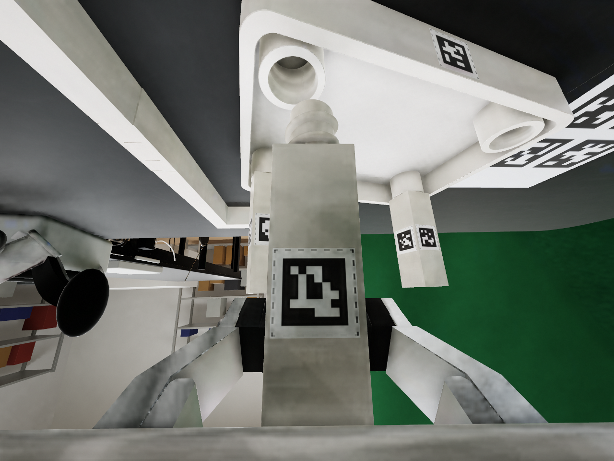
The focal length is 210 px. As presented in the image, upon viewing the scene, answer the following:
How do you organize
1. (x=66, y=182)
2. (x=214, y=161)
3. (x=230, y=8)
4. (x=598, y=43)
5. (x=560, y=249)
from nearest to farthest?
(x=230, y=8) < (x=598, y=43) < (x=214, y=161) < (x=66, y=182) < (x=560, y=249)

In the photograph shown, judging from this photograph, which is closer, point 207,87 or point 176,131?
point 207,87

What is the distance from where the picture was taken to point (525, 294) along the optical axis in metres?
0.743

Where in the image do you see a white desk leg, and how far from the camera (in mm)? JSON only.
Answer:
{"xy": [316, 237], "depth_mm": 67}

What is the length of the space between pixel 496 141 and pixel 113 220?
53.7cm

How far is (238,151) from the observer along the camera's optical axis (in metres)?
0.200

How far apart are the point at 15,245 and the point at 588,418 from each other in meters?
1.607

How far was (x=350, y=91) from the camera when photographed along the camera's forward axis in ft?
0.442

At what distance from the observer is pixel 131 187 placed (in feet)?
0.842

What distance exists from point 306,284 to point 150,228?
1.564 feet

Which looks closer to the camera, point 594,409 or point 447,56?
point 447,56

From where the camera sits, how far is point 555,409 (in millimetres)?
751

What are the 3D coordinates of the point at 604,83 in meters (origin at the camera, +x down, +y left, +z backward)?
(-0.102, -0.206, -0.143)

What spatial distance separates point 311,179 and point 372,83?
10.2 cm

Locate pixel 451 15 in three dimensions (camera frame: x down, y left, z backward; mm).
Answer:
(-108, -73, -104)

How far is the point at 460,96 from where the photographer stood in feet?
0.461

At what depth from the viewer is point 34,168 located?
214 millimetres

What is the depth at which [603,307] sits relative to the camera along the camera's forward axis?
0.695 metres
